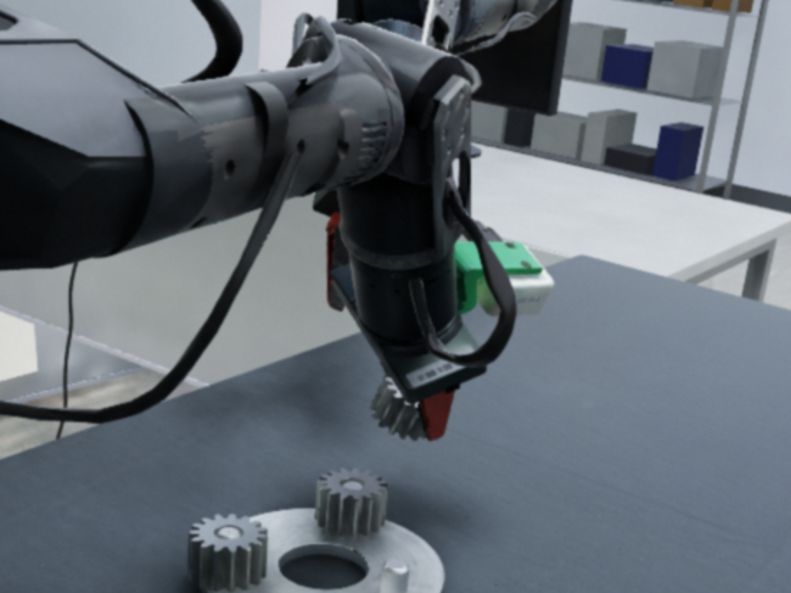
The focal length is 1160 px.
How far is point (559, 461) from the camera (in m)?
0.84
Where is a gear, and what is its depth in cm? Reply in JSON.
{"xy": [361, 511], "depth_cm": 68.6}
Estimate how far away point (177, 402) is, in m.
0.86
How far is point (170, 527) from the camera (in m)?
0.69
